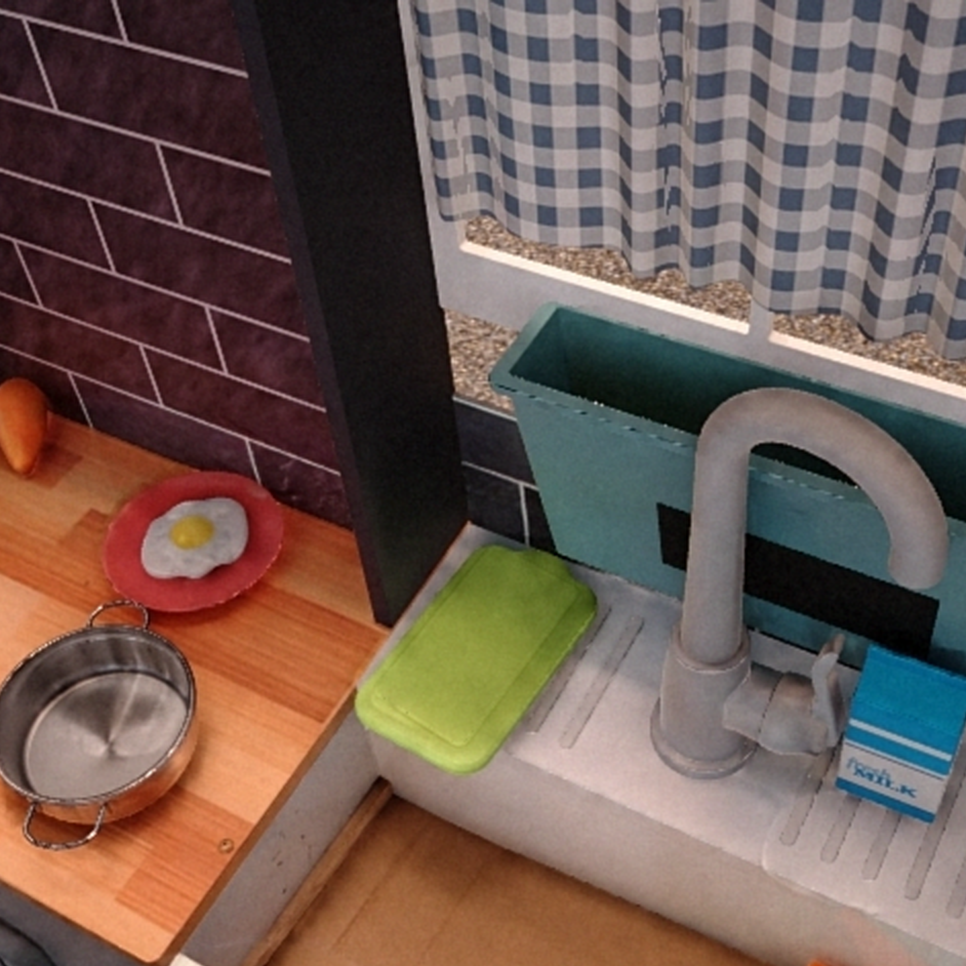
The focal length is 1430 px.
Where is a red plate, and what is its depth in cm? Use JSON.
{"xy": [259, 515], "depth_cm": 76.3}
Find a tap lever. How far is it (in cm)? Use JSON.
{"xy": [813, 727], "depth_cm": 59.8}
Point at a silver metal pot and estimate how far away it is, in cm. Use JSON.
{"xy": [122, 747], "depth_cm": 68.2}
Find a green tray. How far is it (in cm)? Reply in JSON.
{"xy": [483, 614], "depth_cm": 70.6}
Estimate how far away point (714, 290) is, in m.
1.652
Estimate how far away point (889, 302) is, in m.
0.498
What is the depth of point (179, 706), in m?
0.695
